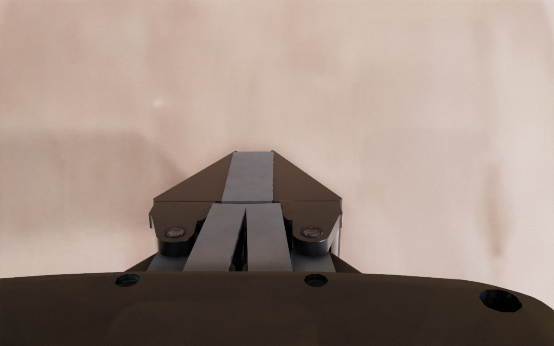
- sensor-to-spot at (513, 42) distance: 18.4 cm
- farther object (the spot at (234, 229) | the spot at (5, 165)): the spot at (5, 165)
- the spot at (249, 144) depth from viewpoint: 17.7 cm
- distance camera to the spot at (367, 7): 18.7 cm
